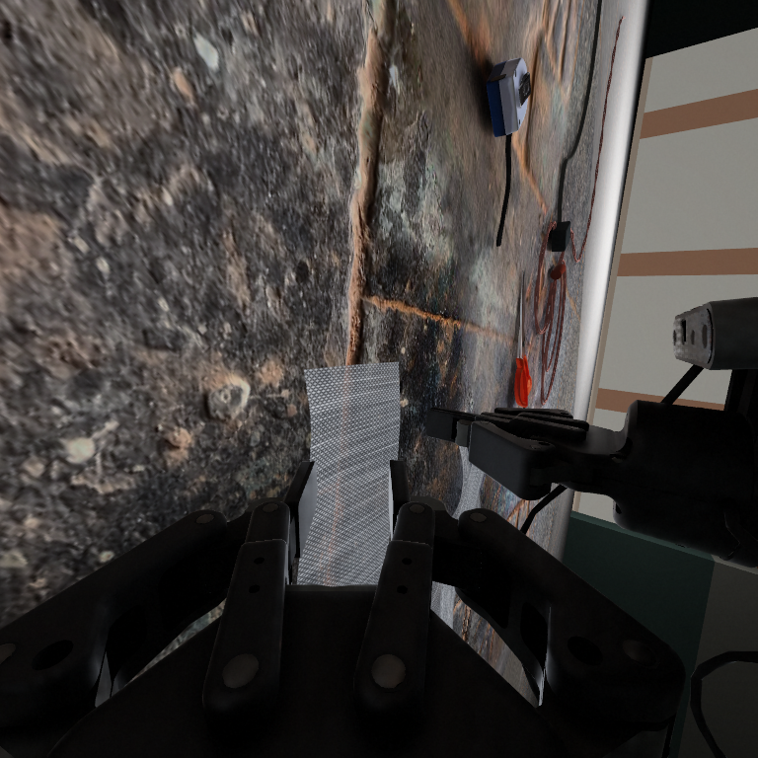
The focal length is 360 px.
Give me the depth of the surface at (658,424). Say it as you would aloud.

One hundred eighty-three millimetres

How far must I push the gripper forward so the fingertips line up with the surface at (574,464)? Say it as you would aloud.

Twenty-four millimetres

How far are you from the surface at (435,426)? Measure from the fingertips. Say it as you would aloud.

One hundred twenty-two millimetres

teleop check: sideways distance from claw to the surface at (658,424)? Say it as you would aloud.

Right one hundred fifty-five millimetres

